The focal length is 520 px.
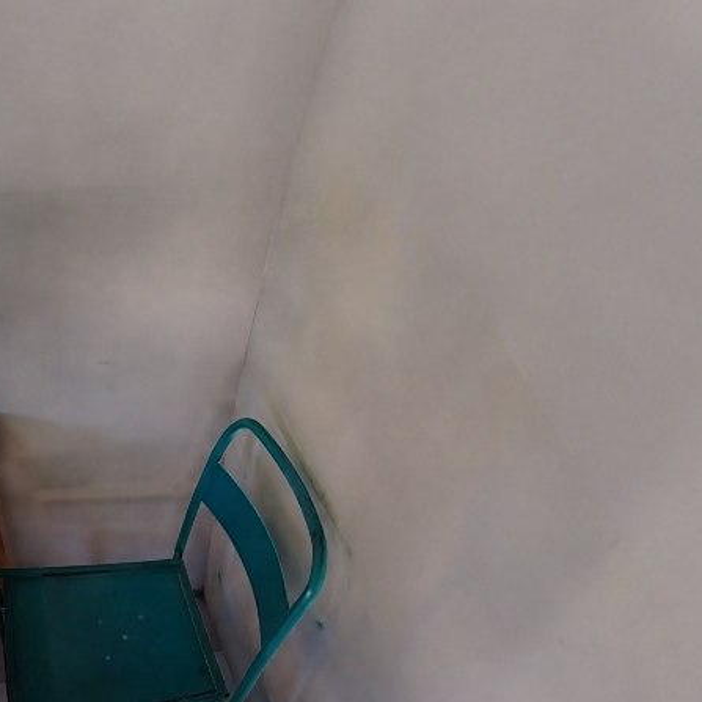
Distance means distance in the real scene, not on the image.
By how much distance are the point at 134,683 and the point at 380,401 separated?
2.101ft

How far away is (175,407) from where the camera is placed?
1006 mm

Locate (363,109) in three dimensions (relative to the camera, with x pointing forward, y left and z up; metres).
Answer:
(0.654, -0.018, 0.329)

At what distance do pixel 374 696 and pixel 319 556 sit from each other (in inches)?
8.27

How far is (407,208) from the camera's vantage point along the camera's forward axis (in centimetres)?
56.7

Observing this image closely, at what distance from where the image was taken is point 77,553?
1.077m

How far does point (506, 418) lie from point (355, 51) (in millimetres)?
569

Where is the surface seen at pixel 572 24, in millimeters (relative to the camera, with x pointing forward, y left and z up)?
(361, -189, 286)

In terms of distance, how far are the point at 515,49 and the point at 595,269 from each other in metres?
0.234

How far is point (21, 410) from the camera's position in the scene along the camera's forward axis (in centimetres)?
85.0

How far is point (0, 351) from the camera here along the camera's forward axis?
0.779 meters

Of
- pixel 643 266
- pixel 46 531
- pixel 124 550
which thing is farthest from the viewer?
pixel 124 550

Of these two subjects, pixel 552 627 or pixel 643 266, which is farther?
pixel 552 627

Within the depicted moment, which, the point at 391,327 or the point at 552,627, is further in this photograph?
the point at 391,327

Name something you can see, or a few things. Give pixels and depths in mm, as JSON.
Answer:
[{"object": "teal chair", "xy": [90, 652], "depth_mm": 711}]

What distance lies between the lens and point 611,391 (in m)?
0.342

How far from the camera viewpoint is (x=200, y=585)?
1.323 m

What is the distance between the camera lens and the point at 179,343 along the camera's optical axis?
3.087ft
